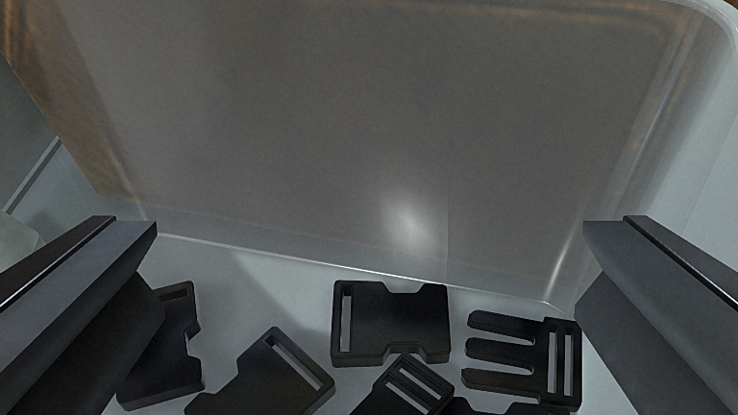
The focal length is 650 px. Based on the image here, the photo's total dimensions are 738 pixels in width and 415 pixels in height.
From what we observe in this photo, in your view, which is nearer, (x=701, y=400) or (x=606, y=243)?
(x=701, y=400)

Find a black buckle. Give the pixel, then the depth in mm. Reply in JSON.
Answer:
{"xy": [259, 370], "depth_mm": 317}

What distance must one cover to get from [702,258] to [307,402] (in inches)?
9.40

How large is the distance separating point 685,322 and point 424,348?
9.81 inches

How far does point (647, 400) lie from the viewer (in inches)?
3.60

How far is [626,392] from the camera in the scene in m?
0.098

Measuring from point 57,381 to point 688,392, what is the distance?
8.3 cm

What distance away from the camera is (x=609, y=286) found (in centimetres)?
11.5

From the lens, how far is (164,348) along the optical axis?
1.070ft

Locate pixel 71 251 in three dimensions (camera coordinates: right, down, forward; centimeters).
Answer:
(-4.6, 0.7, 10.1)

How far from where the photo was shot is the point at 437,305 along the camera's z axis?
338 mm

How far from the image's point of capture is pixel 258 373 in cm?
31.6

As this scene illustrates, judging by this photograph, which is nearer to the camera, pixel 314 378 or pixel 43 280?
pixel 43 280

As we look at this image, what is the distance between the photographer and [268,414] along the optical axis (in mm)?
303

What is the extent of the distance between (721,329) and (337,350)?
25.8cm

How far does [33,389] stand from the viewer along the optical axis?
0.272ft

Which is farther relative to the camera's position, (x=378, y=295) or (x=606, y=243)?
(x=378, y=295)

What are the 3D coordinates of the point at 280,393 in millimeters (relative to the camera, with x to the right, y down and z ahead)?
(-42, 88, 310)
